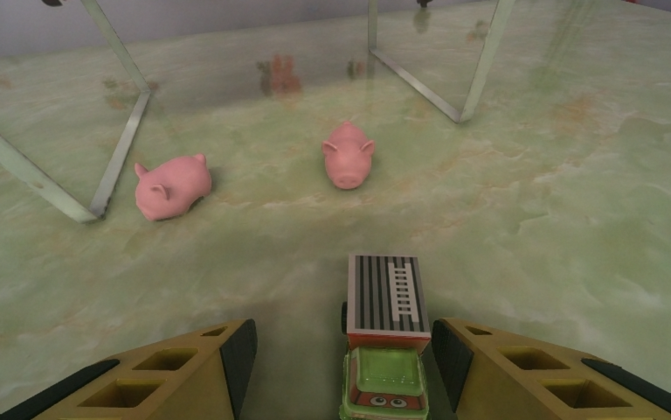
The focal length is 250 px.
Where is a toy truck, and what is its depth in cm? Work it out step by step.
Position in the image: (380, 339)
Opposite edges: (347, 336), (430, 336)
Size in the image = 430 - 347 = 83 px
True size ≈ 2.5 cm
Depth = focal length * true size / size in the image = 250 * 2.5 / 83 = 7.5 cm
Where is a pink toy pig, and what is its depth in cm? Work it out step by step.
Position in the image: (182, 188)
Opposite edges: (169, 161), (177, 215)
Size in the image = sqrt((177 - 169)^2 + (215 - 161)^2) = 55 px
True size ≈ 3.4 cm
Depth = focal length * true size / size in the image = 250 * 3.4 / 55 = 15.5 cm
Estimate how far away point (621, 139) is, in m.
0.186
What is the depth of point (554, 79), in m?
0.254
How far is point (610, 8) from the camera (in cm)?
39.3
